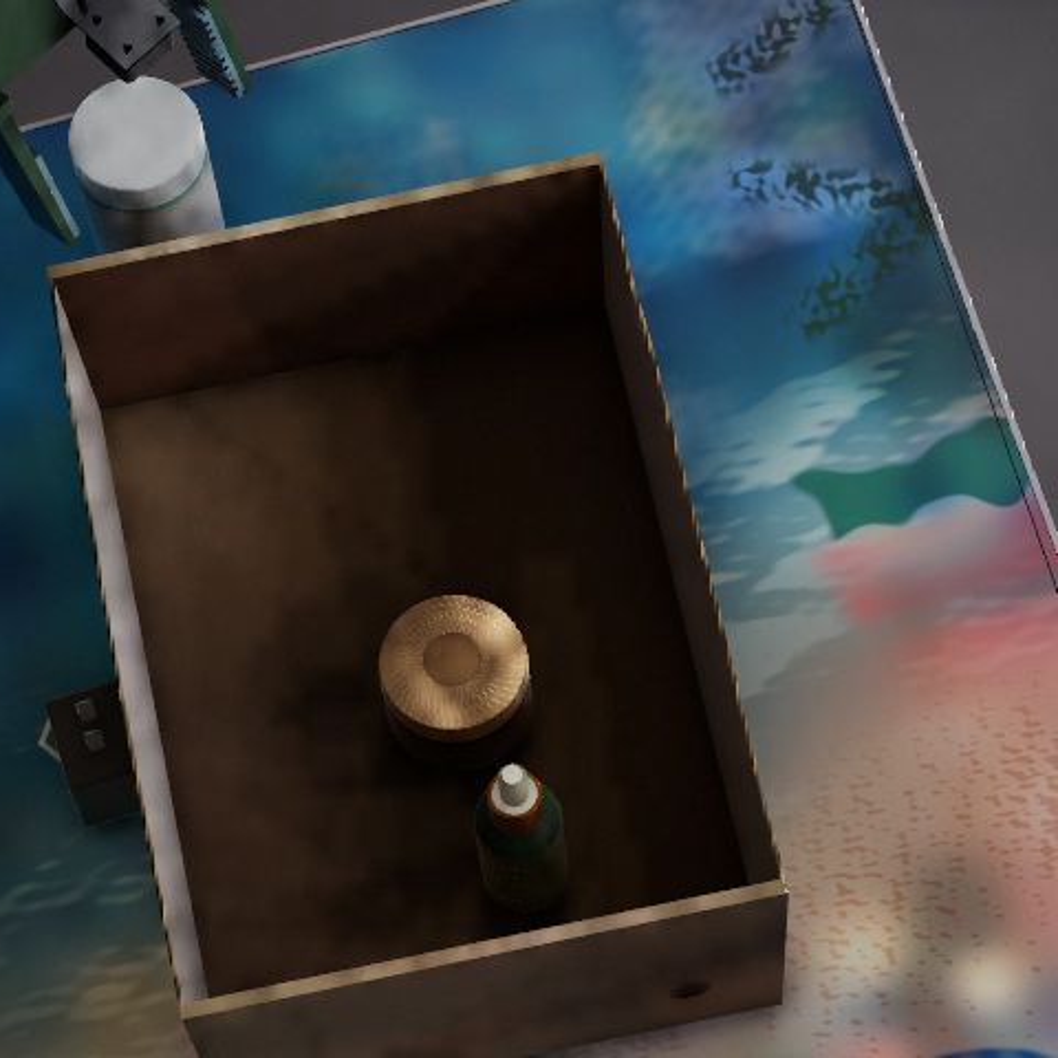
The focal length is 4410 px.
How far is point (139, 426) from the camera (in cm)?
171.6
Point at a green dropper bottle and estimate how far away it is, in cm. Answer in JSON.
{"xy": [543, 876], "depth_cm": 158.1}
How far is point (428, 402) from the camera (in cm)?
170.7
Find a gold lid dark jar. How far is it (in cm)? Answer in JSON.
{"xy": [424, 748], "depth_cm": 162.4}
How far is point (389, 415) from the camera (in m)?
1.706
